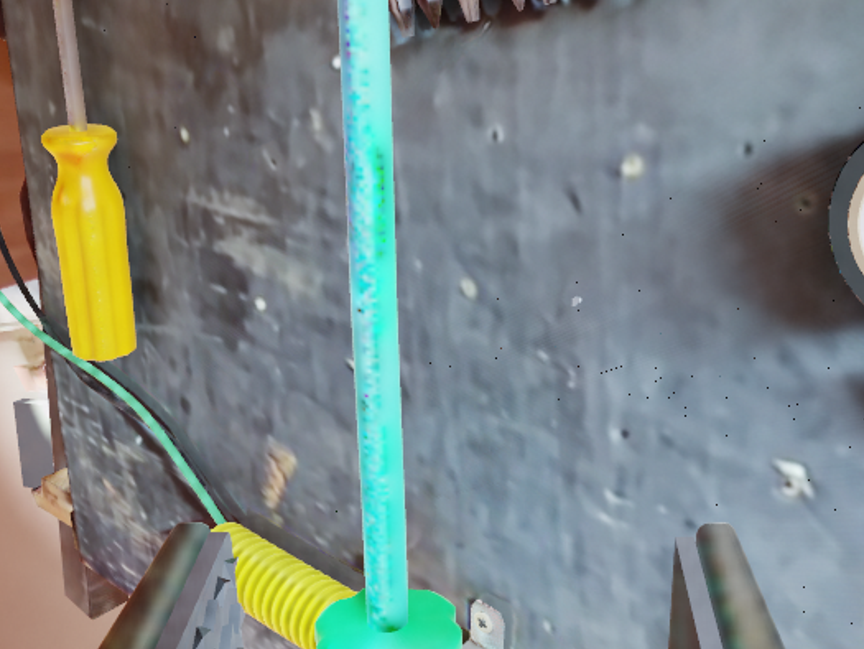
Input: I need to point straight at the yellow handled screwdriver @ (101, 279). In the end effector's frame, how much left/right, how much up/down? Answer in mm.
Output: Aligning the claw with the yellow handled screwdriver @ (101, 279) in the gripper frame takes 140 mm left and 57 mm down.
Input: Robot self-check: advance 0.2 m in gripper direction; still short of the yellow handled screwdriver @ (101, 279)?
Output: yes
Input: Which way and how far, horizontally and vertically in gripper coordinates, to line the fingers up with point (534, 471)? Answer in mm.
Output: The sideways and vertical offset from the gripper's axis to point (534, 471) is 11 mm right and 78 mm down.
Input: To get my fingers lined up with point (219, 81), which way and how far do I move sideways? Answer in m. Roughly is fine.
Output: Around 0.09 m left.
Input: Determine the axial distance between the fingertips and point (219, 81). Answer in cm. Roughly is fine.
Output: Approx. 25 cm.
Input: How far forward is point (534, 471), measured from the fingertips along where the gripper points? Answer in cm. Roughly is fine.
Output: Something like 17 cm.
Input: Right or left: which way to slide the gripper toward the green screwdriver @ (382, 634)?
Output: Left, no doubt.
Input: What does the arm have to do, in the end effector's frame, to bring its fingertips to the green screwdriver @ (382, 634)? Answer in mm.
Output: Move 12 mm left, 21 mm down and 25 mm forward.
